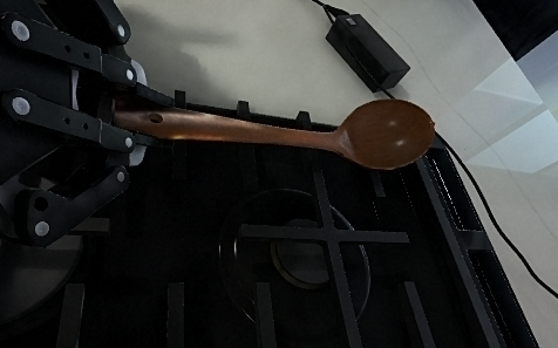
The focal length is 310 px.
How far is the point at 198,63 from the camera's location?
0.346 meters

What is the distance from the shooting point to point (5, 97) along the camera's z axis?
3.76 inches

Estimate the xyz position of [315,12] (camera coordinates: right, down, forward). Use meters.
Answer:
(0.045, -0.232, 0.509)

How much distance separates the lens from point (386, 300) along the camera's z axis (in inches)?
11.47

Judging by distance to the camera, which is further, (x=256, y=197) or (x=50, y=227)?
(x=256, y=197)

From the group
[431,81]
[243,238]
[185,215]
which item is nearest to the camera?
[243,238]

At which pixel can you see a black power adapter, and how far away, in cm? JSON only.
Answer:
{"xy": [358, 38], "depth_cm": 44.0}

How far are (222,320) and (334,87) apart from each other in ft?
1.028

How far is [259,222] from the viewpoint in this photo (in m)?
0.272

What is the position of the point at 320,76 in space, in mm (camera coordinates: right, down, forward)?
(45, -116, 420)

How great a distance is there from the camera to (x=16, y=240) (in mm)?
113

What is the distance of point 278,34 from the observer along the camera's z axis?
0.438 metres

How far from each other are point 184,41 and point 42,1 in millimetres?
140

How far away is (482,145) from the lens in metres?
0.472

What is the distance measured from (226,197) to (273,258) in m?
0.074

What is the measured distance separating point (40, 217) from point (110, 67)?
0.079 m

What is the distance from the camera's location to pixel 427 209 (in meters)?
0.317

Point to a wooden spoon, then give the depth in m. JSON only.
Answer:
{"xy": [387, 121], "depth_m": 0.310}

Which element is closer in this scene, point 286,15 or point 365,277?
point 365,277
